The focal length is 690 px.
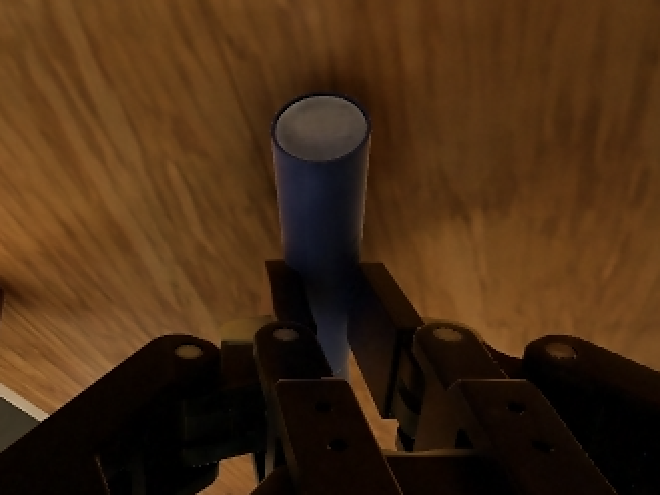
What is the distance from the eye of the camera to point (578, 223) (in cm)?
19.0

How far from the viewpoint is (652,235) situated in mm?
197

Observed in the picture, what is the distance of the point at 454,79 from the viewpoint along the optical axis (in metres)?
0.145

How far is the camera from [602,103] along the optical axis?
0.154m

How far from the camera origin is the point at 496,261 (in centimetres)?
20.3

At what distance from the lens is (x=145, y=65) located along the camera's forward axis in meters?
0.134

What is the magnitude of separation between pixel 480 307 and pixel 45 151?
0.139m

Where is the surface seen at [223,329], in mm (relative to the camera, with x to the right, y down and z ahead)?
(-22, 17, 137)

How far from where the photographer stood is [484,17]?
0.438 feet

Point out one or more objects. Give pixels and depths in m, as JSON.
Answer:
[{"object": "blue marker", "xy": [330, 201], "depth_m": 0.137}]

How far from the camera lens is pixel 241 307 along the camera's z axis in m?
0.217

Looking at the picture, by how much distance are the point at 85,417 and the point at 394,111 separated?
0.295ft

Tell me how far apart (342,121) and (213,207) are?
50mm

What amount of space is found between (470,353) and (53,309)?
0.464 ft

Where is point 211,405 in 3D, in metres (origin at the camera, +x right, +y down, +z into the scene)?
(-0.020, 0.027, 0.116)

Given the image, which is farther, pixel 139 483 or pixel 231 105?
pixel 231 105
